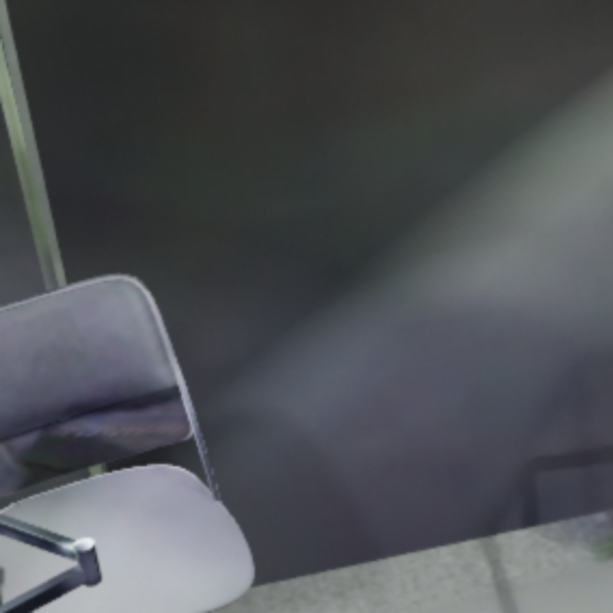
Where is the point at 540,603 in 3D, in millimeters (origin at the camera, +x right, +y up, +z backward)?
(544, -690, -5312)

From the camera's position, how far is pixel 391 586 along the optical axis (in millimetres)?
5423

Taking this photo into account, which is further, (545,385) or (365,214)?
(545,385)

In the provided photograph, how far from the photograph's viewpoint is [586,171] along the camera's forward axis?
16.487ft

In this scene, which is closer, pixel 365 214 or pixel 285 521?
pixel 365 214

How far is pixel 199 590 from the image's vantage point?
429.7 cm

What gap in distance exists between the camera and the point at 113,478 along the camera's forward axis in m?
4.619

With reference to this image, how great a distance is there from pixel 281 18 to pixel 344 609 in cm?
148.6

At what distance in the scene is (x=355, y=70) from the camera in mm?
4780

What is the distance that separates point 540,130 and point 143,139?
86.4 cm

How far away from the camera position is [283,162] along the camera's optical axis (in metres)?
4.866

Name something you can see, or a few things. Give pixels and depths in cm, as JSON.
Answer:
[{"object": "high chair", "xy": [70, 350], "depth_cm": 444.4}]

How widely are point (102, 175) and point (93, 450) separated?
605 mm

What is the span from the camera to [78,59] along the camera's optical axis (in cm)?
464.2

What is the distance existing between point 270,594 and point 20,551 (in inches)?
44.83

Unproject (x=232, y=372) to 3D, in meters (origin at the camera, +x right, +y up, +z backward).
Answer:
(-0.168, -0.149, -5.130)

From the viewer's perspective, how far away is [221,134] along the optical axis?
480.0 centimetres
